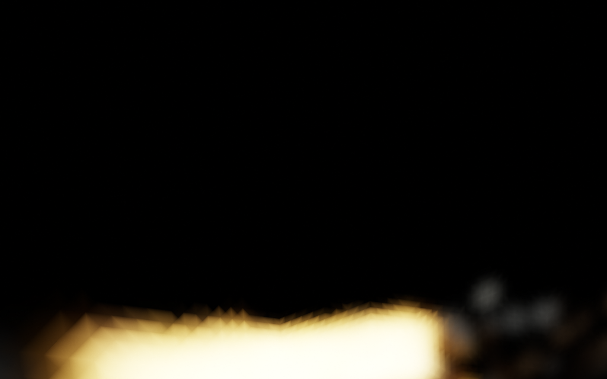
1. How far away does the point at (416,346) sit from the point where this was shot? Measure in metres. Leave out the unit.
2.73
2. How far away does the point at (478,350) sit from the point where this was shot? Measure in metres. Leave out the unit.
2.77
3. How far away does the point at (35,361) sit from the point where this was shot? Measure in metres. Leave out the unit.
2.58
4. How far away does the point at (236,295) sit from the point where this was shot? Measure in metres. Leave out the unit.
2.61
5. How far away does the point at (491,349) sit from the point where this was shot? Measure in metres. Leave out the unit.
2.77
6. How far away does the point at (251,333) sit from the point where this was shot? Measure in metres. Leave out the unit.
2.65
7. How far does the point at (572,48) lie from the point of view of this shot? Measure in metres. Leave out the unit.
2.54
